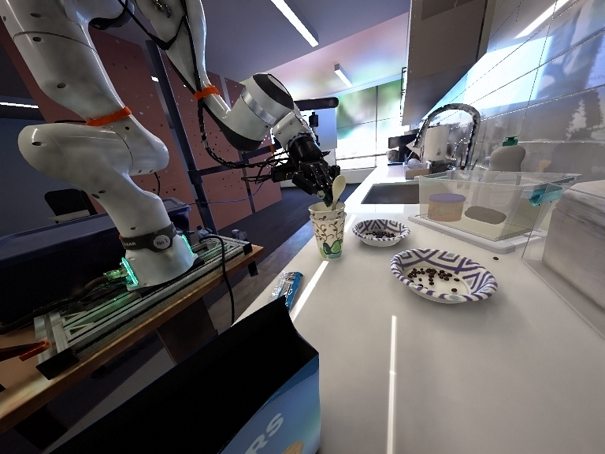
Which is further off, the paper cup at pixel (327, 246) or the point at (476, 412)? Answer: The paper cup at pixel (327, 246)
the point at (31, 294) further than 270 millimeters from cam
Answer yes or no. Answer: Yes
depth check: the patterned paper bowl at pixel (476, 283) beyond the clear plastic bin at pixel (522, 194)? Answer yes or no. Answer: No
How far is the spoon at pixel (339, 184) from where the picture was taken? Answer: Approx. 370 millimeters
